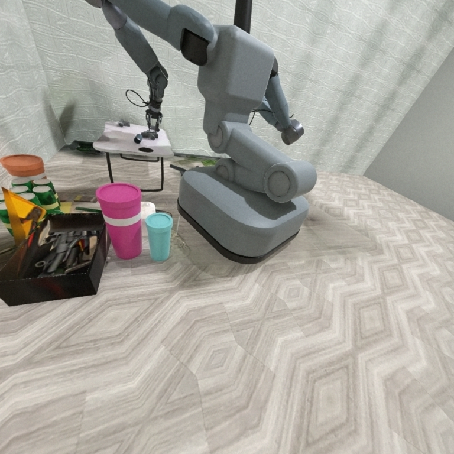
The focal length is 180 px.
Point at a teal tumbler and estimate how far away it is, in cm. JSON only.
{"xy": [156, 239], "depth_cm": 67.8}
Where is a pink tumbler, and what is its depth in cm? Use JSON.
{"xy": [129, 239], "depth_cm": 67.2}
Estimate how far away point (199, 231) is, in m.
0.865
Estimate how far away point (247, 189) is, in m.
0.871
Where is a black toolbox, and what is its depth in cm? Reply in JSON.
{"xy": [41, 268], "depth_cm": 57.9}
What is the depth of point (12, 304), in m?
0.521
